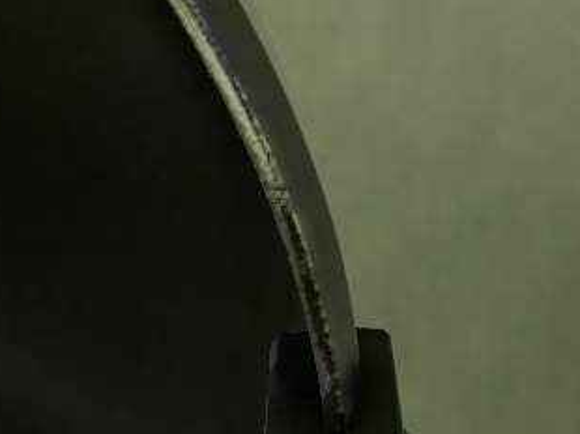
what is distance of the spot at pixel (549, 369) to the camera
Its depth is about 30 centimetres.
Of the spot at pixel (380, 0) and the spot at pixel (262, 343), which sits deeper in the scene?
Probably the spot at pixel (380, 0).
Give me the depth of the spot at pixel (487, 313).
Approximately 30 centimetres.
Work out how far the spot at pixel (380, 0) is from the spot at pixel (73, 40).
12 centimetres or so.
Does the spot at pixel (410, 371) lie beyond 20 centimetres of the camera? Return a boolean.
true
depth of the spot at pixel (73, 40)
The depth is 17 centimetres.
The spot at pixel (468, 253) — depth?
30 centimetres.
